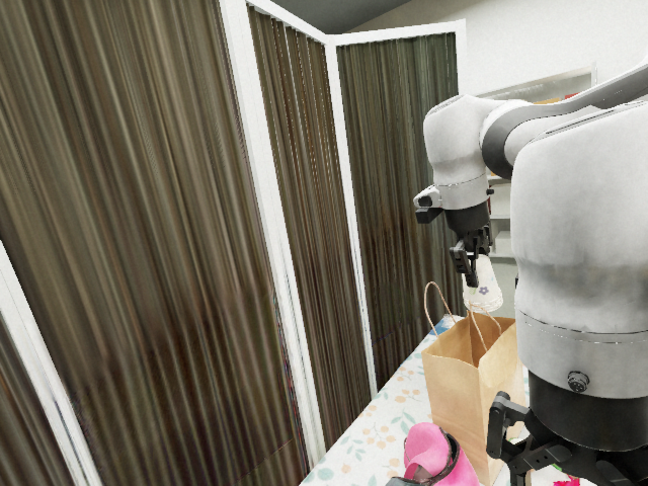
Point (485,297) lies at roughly 0.65 m from the camera.
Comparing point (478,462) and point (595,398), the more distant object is point (478,462).
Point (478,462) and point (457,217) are 0.46 m apart.
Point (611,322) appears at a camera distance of 0.20 m.
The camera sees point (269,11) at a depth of 0.84 m.
